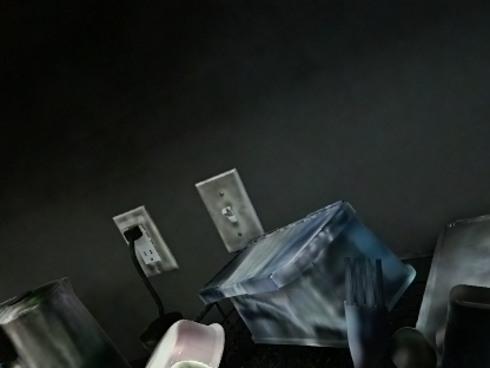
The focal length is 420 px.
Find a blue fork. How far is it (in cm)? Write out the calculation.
Pixel: (369, 324)
Edges: (349, 347), (388, 344)
Span in the image = sqrt((388 - 349)^2 + (347 - 344)^2) = 39 px
Real span: about 2.7 cm
Depth = focal length * real span / span in the image = 420 * 2.7 / 39 = 29.1 cm
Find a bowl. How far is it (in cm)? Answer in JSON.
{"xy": [193, 342], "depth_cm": 42.8}
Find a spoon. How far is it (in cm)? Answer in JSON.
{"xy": [418, 359], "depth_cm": 27.3}
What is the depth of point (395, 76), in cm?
44.2
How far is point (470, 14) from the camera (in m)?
0.397
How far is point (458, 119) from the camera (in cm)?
43.9
